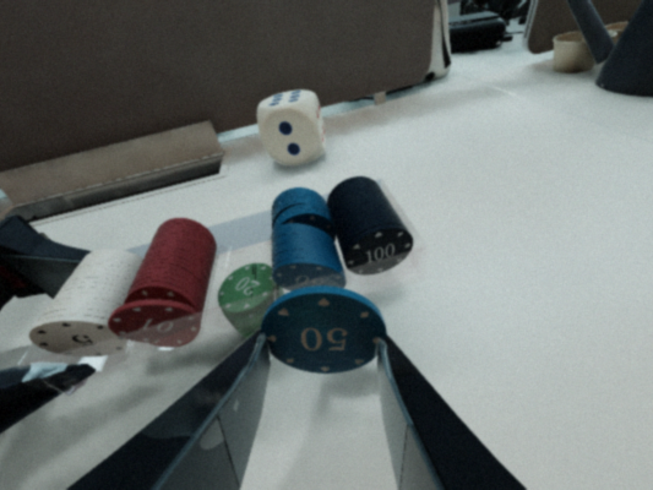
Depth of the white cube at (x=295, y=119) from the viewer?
34.4 cm.
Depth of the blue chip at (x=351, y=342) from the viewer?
8.1 cm.
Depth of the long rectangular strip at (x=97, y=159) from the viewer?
47.1 cm.
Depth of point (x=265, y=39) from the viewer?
42.5 cm.
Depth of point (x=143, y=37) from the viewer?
40.4 cm.
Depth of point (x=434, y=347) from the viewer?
16.6 cm.
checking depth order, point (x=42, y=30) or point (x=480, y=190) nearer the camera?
Point (x=480, y=190).
